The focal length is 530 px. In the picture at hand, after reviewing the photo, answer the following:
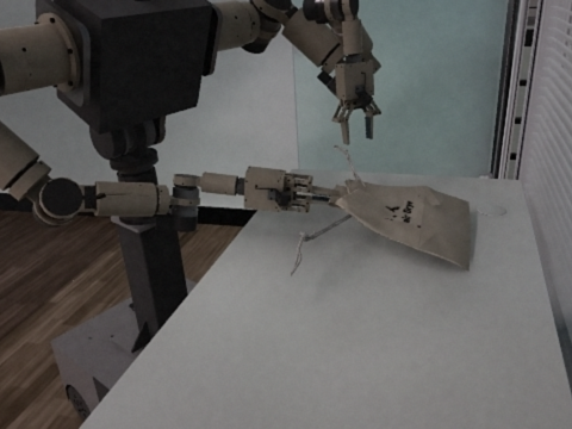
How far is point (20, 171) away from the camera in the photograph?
1.027 meters

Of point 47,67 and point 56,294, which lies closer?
point 47,67

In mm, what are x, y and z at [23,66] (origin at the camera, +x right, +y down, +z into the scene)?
(-487, -275, 975)

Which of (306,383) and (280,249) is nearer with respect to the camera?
(306,383)

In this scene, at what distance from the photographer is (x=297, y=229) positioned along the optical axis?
1.166 meters

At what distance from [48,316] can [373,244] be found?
1749mm

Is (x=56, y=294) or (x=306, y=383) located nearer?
(x=306, y=383)

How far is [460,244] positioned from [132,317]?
44.09 inches

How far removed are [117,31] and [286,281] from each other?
0.596 meters

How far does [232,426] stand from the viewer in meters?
0.673

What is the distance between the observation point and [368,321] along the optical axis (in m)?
0.854

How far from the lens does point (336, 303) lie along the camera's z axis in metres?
0.904

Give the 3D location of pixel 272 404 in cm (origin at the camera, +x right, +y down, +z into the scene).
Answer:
(-1.8, 25.3, 70.3)

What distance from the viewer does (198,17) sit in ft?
3.881

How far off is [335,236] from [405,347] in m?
0.373

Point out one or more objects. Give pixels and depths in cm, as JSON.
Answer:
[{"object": "beige cloth drawstring bag", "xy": [429, 219], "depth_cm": 106.7}]

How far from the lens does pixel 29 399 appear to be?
6.000ft

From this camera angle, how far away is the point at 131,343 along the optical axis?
1.575 m
